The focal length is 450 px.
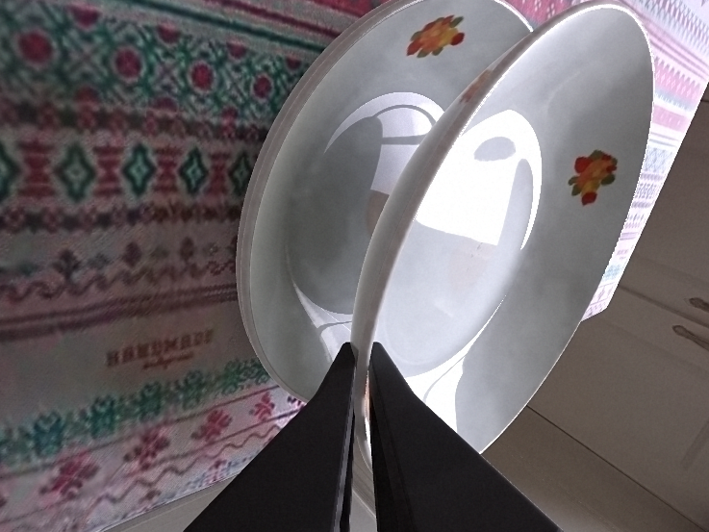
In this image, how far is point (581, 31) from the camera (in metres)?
0.133

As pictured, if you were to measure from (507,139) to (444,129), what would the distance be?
0.079 m

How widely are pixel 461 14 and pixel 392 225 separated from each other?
0.103 m

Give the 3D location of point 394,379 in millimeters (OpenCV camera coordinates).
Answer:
(9, 25, 101)

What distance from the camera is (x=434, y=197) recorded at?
0.152 m

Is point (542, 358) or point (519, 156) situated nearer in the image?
point (519, 156)

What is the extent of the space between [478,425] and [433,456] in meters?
0.151

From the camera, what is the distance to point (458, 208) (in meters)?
0.162

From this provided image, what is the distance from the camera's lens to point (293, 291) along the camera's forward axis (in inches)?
7.52

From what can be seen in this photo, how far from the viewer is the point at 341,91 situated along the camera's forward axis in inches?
6.32

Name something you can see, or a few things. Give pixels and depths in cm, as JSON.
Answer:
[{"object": "white deep plate", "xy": [466, 219], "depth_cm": 16.8}]

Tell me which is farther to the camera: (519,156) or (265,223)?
(519,156)

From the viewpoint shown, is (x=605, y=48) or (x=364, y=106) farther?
(x=364, y=106)

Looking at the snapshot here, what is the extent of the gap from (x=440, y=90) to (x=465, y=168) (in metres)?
0.060

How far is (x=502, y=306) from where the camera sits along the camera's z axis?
0.227m

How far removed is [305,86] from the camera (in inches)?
5.00

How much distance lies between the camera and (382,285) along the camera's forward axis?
0.101 meters

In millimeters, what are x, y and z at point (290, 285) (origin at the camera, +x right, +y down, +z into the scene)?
(-27, 8, 188)
